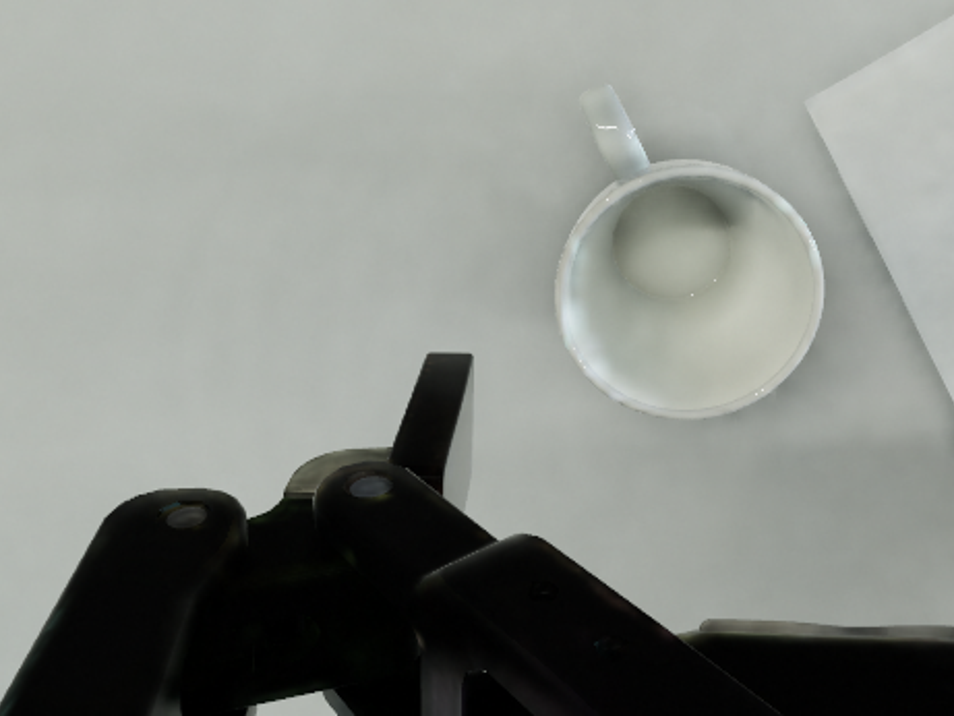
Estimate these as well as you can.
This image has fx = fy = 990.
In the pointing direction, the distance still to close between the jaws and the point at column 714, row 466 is 11.1cm.
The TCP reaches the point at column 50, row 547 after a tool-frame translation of 18.5cm left, 10.7cm down and 11.1cm forward.
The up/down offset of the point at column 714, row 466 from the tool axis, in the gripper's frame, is 8.1cm down.
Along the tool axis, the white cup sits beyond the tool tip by 10.5cm.
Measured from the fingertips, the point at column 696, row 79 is 11.7cm away.
